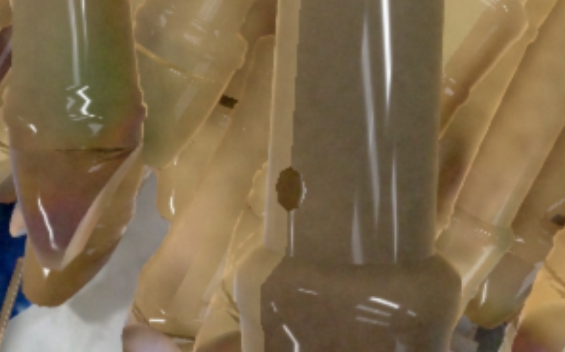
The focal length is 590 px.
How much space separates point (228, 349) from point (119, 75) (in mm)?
73

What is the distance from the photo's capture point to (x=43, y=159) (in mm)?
143

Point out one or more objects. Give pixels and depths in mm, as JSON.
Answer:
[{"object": "recorder", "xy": [338, 286], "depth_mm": 67}]

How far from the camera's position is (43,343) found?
1.317ft

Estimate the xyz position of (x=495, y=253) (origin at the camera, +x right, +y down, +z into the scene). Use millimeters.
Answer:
(68, 25, 184)

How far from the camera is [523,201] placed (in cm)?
19.0

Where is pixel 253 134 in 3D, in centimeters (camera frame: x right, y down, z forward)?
(-0.8, -1.2, 17.8)

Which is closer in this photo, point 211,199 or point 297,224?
point 297,224

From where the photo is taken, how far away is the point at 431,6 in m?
0.070

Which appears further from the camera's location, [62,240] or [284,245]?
[62,240]

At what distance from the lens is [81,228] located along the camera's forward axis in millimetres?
162

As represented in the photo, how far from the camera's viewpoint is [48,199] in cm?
14.6

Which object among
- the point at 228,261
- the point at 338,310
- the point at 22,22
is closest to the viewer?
the point at 338,310

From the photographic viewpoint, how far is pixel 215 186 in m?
0.185

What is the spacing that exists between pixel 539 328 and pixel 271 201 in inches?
4.22

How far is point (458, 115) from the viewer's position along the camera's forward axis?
170 millimetres

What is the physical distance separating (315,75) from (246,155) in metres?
0.112
